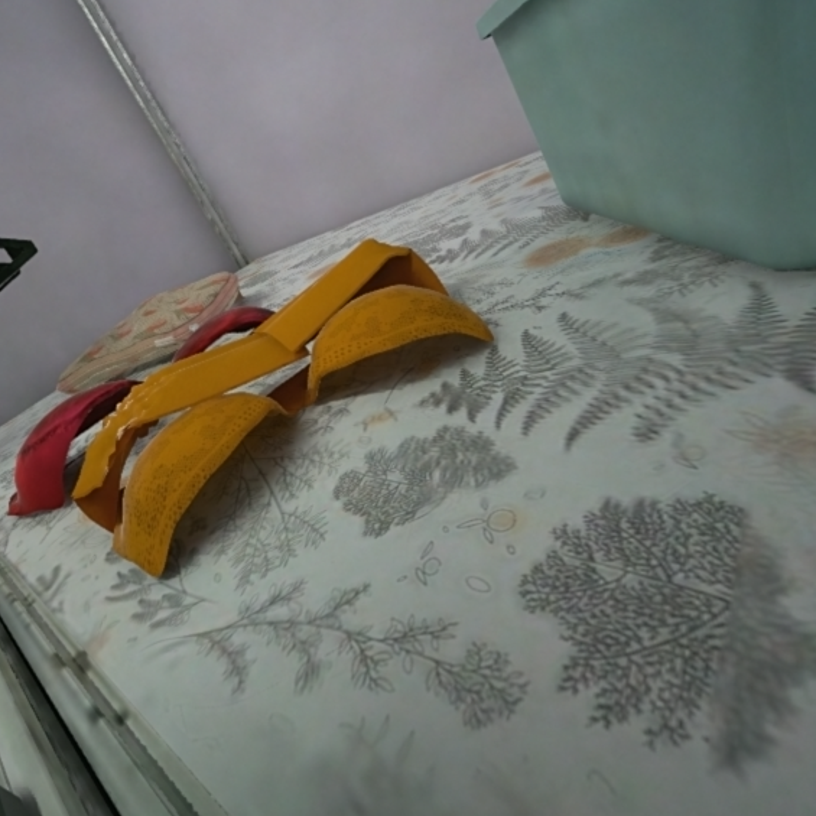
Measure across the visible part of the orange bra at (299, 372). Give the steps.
Physical span ≈ 25.1 cm
Opposite edges: (90, 519), (437, 276)
Span in pixels = √((437 − 90)² + (519 − 276)²) = 424 px
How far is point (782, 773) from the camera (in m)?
0.078
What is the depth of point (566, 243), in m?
0.315
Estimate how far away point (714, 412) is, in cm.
14.5
